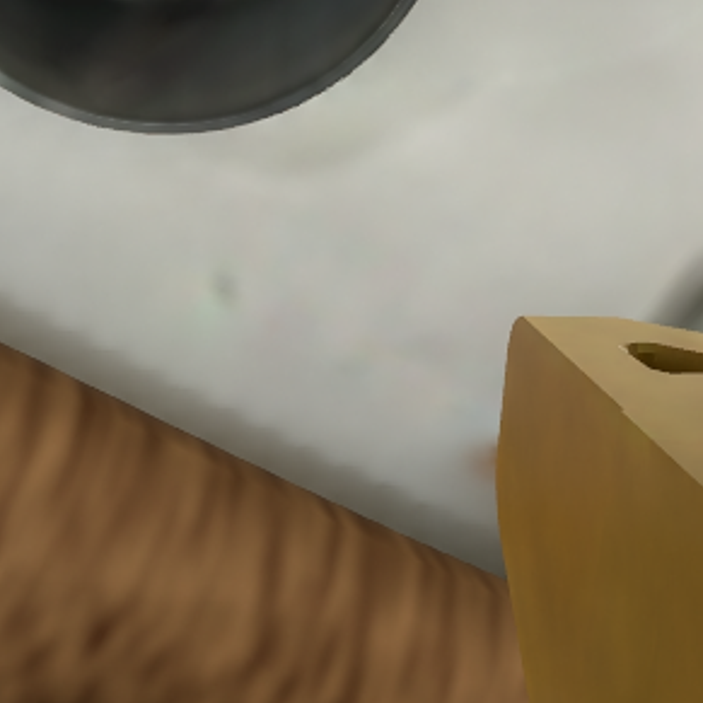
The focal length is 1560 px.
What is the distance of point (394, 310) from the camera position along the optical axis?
243mm

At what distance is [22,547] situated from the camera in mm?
224

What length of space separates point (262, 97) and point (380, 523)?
118 mm

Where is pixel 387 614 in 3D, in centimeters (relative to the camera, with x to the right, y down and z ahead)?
(0.5, 4.1, 25.1)

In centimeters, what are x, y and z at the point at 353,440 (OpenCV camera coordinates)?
(0.0, 1.5, 26.0)

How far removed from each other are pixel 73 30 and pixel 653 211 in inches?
3.83

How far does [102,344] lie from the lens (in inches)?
9.62

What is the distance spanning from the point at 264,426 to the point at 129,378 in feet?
0.079

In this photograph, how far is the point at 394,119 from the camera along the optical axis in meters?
0.222

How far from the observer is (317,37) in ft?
0.564

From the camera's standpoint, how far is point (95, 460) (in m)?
0.231

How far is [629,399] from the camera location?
0.070m

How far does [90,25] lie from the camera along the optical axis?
0.179 metres

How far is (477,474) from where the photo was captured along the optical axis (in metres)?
0.266

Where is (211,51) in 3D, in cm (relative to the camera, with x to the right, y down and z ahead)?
(-1.6, -3.5, 17.8)
